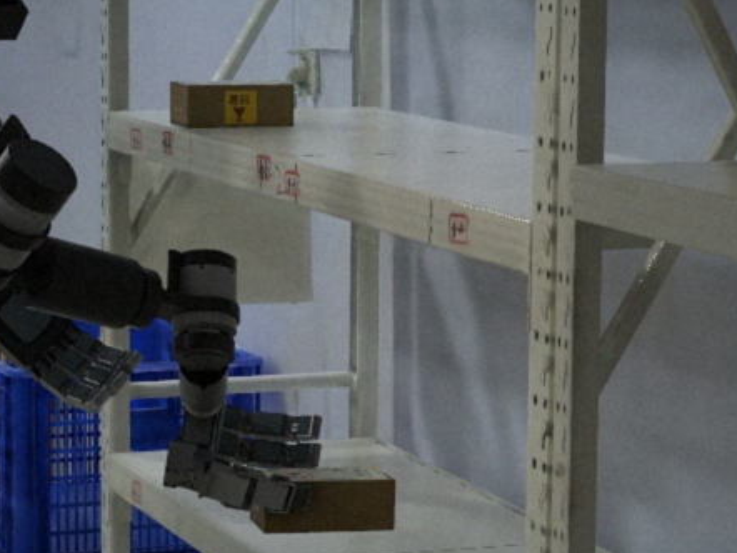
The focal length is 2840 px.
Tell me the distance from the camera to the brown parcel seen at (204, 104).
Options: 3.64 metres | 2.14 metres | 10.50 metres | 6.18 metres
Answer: 3.64 metres
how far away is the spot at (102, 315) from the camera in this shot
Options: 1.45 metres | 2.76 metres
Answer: 2.76 metres
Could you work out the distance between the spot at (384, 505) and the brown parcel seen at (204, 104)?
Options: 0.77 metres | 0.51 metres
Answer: 0.77 metres
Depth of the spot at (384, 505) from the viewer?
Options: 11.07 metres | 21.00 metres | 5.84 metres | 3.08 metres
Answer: 3.08 metres
